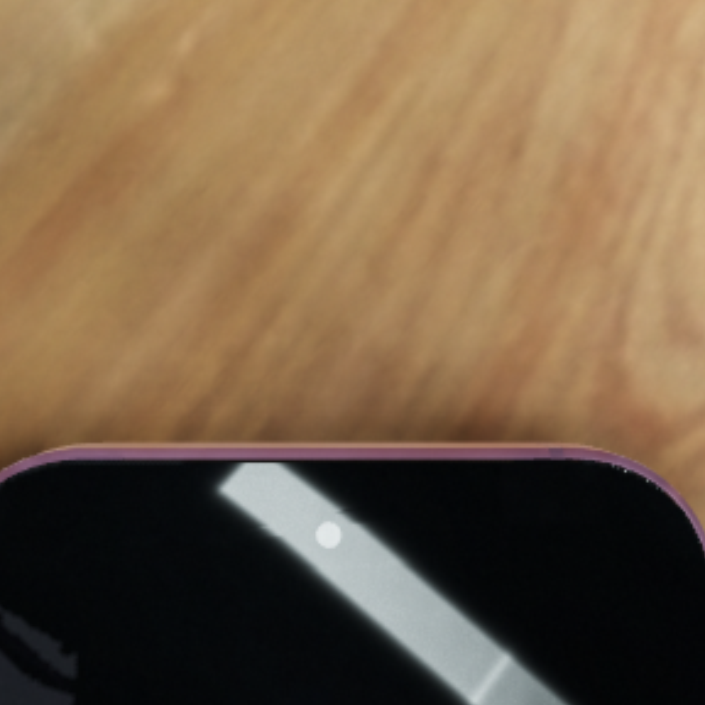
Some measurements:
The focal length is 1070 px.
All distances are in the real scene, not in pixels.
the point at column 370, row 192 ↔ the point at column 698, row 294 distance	3cm
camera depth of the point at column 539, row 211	11cm
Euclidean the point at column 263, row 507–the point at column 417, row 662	2cm
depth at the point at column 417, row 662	10cm
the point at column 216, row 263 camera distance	11cm
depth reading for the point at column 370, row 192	11cm
